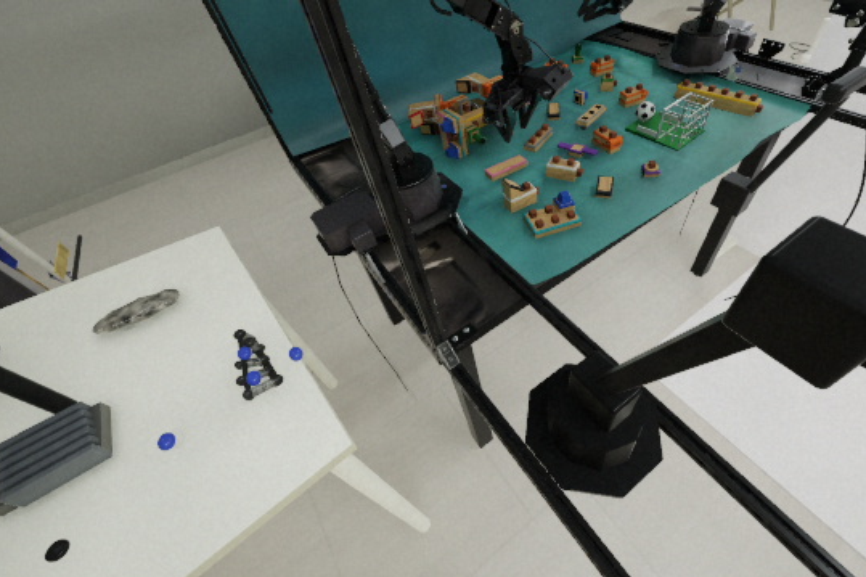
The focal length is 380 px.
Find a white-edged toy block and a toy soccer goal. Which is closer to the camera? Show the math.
White-edged toy block: at (567, 167), depth ≈ 80.5 cm
Toy soccer goal: at (654, 129), depth ≈ 91.2 cm
Compare the depths: 80.5 < 91.2
Answer: white-edged toy block
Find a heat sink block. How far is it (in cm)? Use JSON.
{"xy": [49, 460], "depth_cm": 52.3}
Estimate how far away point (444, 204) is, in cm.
77.4
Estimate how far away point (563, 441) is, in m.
0.430
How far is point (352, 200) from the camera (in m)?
0.739
